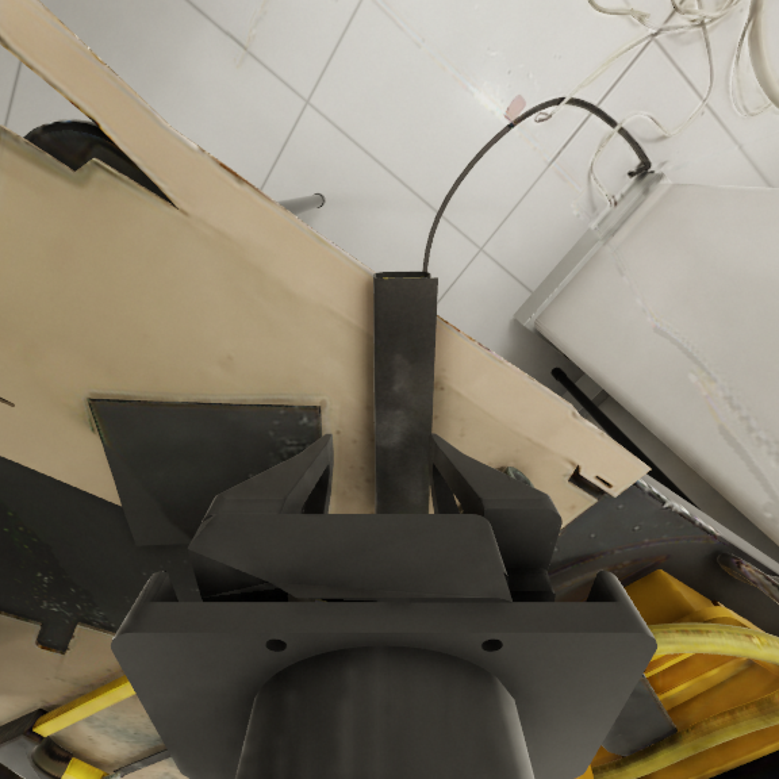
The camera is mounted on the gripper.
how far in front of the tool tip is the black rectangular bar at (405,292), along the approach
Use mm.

11

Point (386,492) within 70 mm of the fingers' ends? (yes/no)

Yes

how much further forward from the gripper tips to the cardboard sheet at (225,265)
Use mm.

27

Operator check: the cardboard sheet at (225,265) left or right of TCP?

left

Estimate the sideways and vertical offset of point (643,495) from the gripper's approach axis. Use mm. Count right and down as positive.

[156, 60]

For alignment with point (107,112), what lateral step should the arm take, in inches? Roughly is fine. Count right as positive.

-4

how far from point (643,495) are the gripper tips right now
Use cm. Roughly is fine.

17

